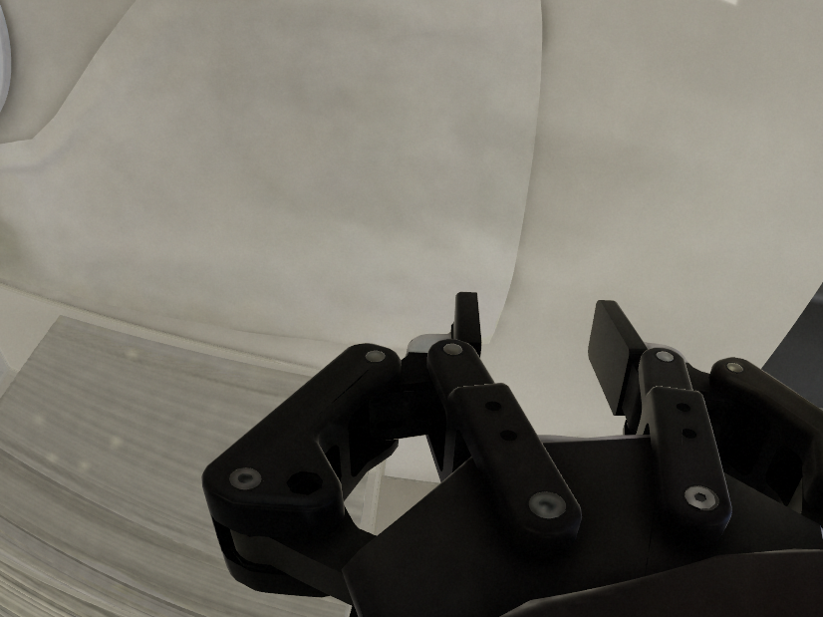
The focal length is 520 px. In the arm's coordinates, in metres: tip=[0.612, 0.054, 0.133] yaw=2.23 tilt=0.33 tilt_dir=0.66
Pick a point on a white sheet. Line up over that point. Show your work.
White sheet: at (345, 80)
Where the gripper would land: (521, 230)
Error right in the image ~ -0.070 m
Error up in the image ~ 0.060 m
Image right, in the arm's axes = (cos(yaw), sin(yaw)) = (cos(2.23), sin(2.23)) = (-0.612, 0.790)
Image up, in the arm's axes = (-sin(yaw), cos(yaw)) = (-0.790, -0.612)
Move = error right * image right + error up * image up = -0.070 * (-0.612, 0.790) + 0.060 * (-0.790, -0.612) = (-0.005, -0.092) m
Goal = tip + move = (0.612, 0.054) + (-0.005, -0.092) = (0.607, -0.038) m
Distance to move = sqrt((-0.005)**2 + (-0.092)**2) = 0.092 m
Lined up to begin with (within 0.02 m)? 0.092 >= 0.02, so no
